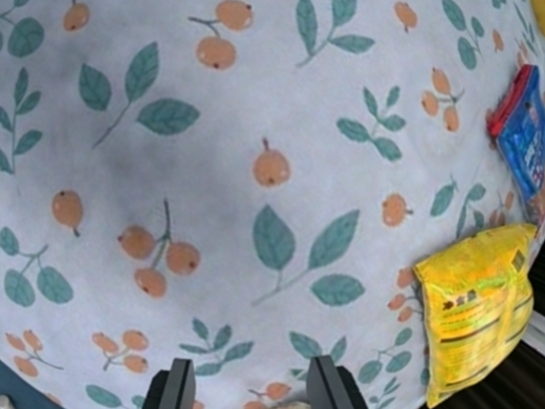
Question: What is the spot at pixel column 542, row 159's position relative to the fingertips, in the tool frame?
A: left by 13 inches; up by 4 inches; forward by 4 inches
B: right by 13 inches; up by 4 inches; forward by 4 inches
C: left by 13 inches; down by 4 inches; forward by 4 inches
D: right by 13 inches; down by 4 inches; forward by 4 inches
Answer: B: right by 13 inches; up by 4 inches; forward by 4 inches

Question: Want to know: the spot at pixel column 149, row 340 or the yellow snack bag at column 476, row 301, nearer the gripper tips?
A: the spot at pixel column 149, row 340
B: the yellow snack bag at column 476, row 301
Answer: A: the spot at pixel column 149, row 340

Question: Determine if the spot at pixel column 315, row 6 is positioned left of the end effector.
A: Yes
B: No
Answer: B: No

Question: Should the gripper go up or down in the onboard camera view so it's aimed squarely at the spot at pixel column 315, row 6?
A: down
B: up
Answer: B: up

